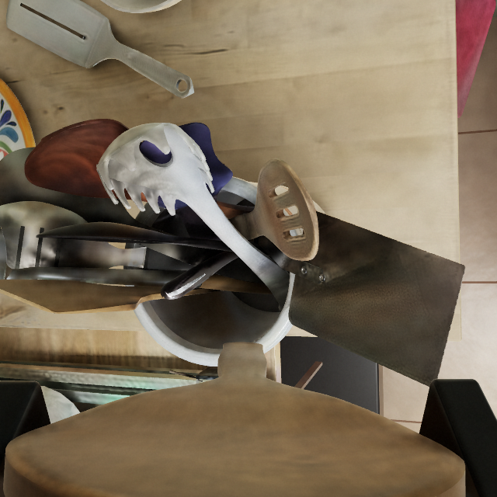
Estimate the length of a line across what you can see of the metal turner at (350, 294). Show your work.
Physical size: about 7.8 cm
Endpoints: (332, 343), (373, 232)
Apparent size = sqrt((373 - 332)^2 + (343 - 232)^2) = 118 px
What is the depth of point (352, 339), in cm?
35.1
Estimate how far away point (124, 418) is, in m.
0.108
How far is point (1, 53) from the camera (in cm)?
66.3
